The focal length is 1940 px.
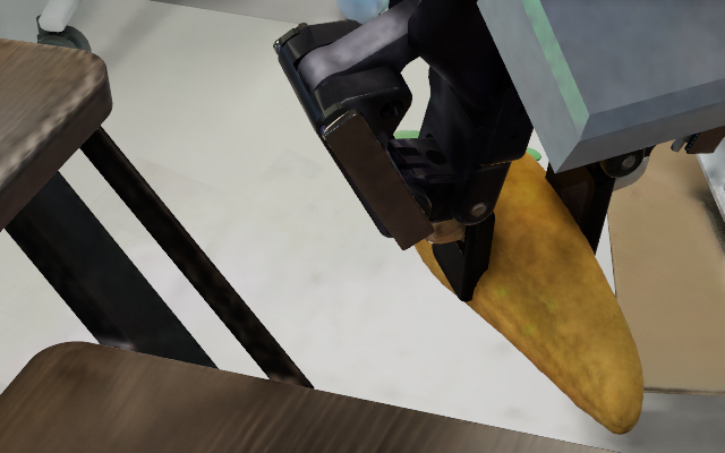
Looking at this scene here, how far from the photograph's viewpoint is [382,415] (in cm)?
69.7

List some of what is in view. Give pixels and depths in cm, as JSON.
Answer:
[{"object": "plush toy", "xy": [590, 339], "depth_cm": 49.8}]

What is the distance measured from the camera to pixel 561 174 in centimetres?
53.2

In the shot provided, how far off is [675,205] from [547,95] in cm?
144.1

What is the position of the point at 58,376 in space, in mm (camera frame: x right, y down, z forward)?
(-114, 56, 728)

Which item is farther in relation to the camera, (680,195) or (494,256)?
(680,195)

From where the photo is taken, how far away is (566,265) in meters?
0.515

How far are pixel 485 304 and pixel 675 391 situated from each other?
1.045 meters

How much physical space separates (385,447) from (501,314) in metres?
0.175

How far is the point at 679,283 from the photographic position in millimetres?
1662

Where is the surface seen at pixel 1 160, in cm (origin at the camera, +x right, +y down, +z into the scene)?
(-11.3, -2.1, 60.8)

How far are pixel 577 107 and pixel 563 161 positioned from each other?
1.3cm

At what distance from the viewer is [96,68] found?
65.3 cm

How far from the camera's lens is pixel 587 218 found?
0.524 meters

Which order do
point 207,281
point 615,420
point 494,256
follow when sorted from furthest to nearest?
point 207,281 → point 494,256 → point 615,420

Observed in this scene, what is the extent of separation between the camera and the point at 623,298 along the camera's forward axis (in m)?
1.639

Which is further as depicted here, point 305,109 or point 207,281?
point 207,281

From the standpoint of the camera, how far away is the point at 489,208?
0.498 m
